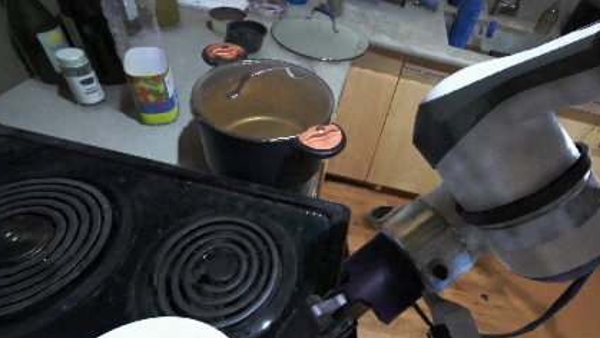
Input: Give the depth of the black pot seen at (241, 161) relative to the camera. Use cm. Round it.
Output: 51 cm
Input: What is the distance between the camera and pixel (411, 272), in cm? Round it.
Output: 28 cm
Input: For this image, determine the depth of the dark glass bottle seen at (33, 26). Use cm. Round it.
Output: 66 cm
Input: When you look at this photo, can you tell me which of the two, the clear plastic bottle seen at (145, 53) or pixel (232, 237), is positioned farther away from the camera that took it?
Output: the clear plastic bottle seen at (145, 53)
